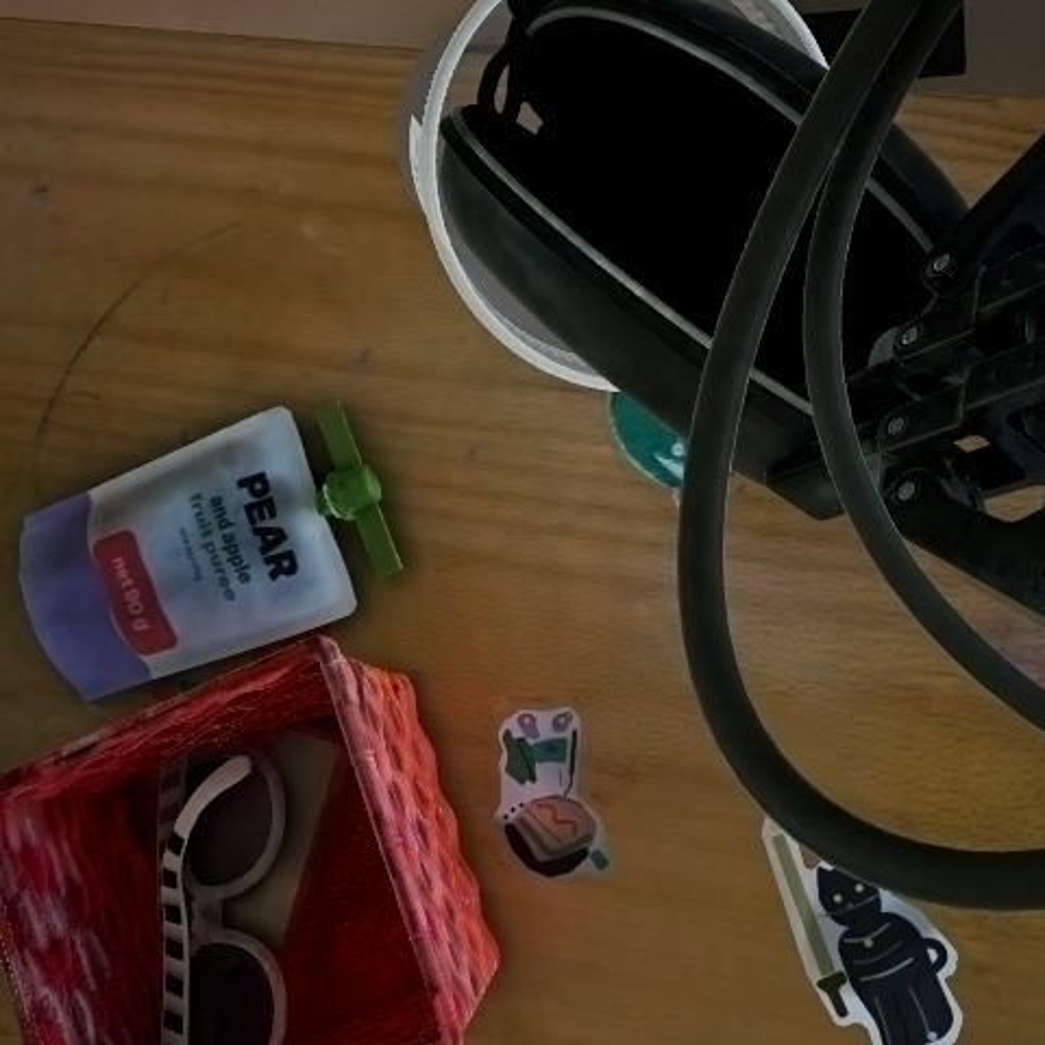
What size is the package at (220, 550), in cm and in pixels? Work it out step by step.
Physical span: about 11.5 cm
Edge pixels: (34, 633), (330, 502)
Span in pixels = sqrt((330 - 34)^2 + (633 - 502)^2) = 324 px
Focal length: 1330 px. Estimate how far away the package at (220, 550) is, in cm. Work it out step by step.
Depth = focal length * physical span / span in pixels = 1330 * 11.5 / 324 = 47.2 cm
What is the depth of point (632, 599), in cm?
48.0
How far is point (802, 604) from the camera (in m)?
0.471
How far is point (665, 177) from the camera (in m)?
0.351
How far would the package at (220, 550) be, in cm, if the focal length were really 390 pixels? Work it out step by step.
Depth = focal length * physical span / span in pixels = 390 * 11.5 / 324 = 13.8 cm
